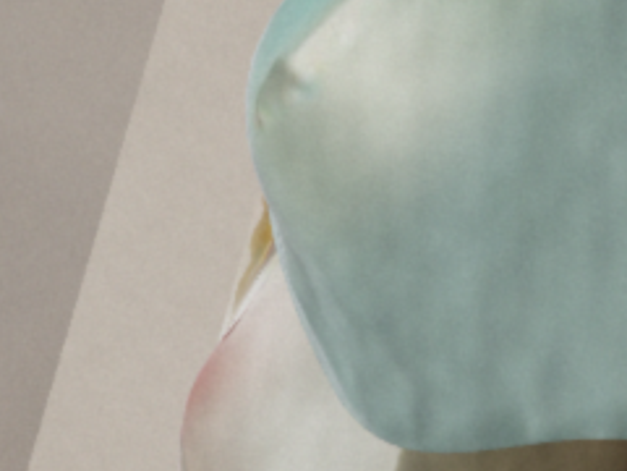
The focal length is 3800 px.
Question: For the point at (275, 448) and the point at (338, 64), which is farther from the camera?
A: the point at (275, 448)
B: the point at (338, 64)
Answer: A

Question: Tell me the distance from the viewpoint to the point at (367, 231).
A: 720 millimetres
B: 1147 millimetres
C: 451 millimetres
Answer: B

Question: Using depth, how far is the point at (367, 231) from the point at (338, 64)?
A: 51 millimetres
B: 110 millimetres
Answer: A

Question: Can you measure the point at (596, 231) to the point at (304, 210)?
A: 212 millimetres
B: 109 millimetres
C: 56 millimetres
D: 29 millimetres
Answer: B

